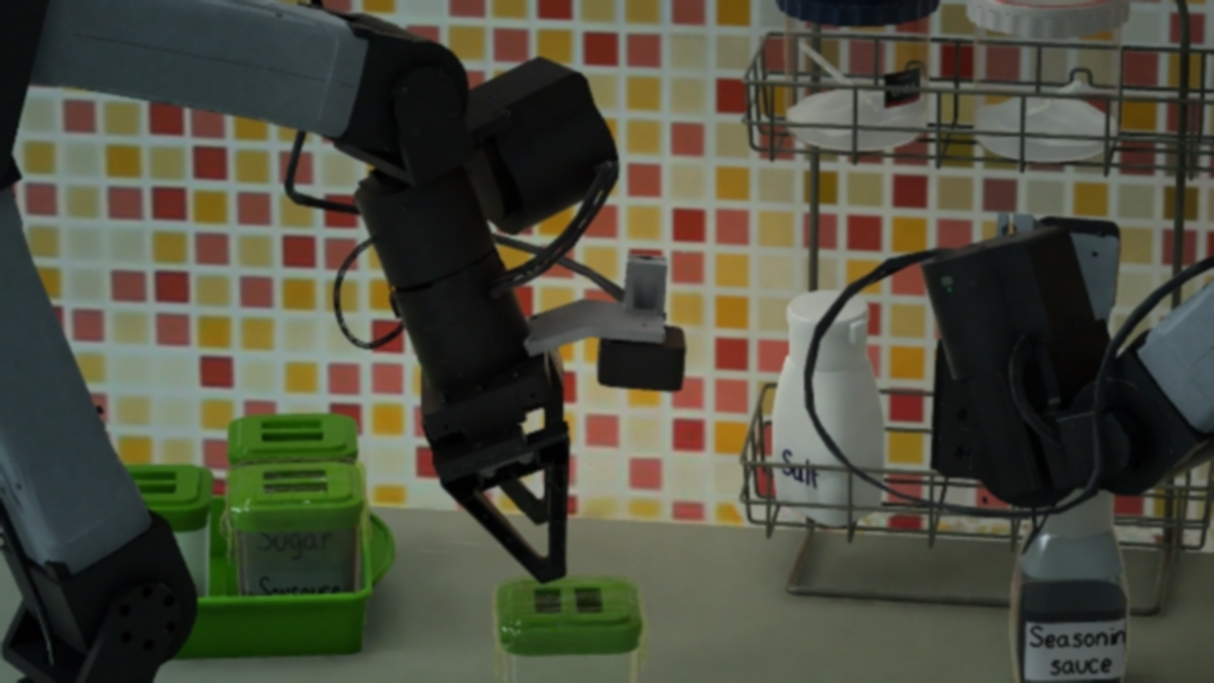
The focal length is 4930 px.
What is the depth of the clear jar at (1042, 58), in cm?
261.6
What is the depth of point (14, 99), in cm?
223.2
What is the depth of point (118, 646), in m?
2.344
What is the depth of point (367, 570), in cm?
265.1
